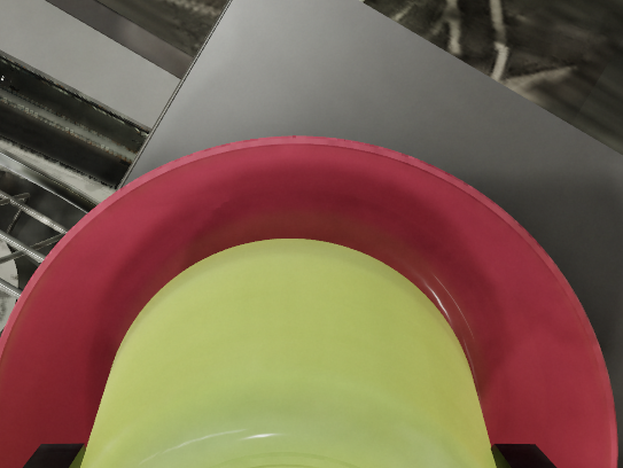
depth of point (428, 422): 113mm
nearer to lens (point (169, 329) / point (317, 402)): Point (317, 402)
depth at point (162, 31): 1076mm
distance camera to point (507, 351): 215mm
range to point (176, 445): 108mm
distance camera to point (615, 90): 1091mm
